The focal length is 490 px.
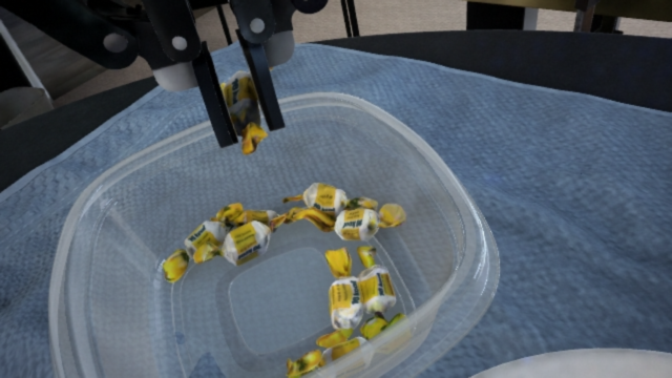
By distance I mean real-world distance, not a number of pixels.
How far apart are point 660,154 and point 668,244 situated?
0.230 feet

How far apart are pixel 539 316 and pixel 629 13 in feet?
1.325

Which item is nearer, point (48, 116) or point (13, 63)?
point (48, 116)

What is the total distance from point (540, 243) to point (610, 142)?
0.088m

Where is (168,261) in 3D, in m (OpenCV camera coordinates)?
(-0.091, 0.039, 0.266)

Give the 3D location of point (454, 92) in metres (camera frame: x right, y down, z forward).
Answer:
(0.084, -0.069, 0.351)

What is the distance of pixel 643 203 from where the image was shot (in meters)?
0.247

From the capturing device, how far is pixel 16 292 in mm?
279

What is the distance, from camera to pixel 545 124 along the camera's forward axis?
12.31 inches

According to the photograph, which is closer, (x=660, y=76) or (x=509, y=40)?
(x=660, y=76)

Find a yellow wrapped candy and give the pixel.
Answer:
[361,221]

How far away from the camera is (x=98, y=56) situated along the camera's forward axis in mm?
151

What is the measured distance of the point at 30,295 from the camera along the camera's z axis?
26.9cm

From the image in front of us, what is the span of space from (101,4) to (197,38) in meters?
0.035

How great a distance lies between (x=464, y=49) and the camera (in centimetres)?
40.3

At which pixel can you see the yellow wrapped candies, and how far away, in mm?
(312, 195), 280 mm

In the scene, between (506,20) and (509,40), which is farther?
(506,20)

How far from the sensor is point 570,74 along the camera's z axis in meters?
0.354

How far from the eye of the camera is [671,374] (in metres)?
0.122
